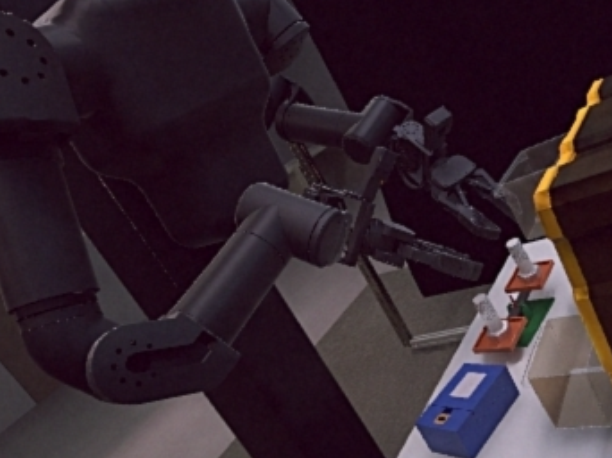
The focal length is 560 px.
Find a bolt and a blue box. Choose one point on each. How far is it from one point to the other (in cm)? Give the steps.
Bolt: pixel (496, 326), depth: about 87.8 cm
Blue box: pixel (487, 396), depth: about 75.4 cm
Difference across the image: about 9.3 cm
Depth difference = 87.8 - 75.4 = 12.4 cm
Straight-line distance = sqrt(difference across the image^2 + depth difference^2) = sqrt(9.3^2 + 12.4^2) = 15.5 cm
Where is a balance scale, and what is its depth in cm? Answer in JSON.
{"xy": [528, 310], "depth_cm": 94.3}
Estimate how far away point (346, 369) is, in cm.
259.9
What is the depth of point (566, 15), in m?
1.864
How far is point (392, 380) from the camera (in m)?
2.302
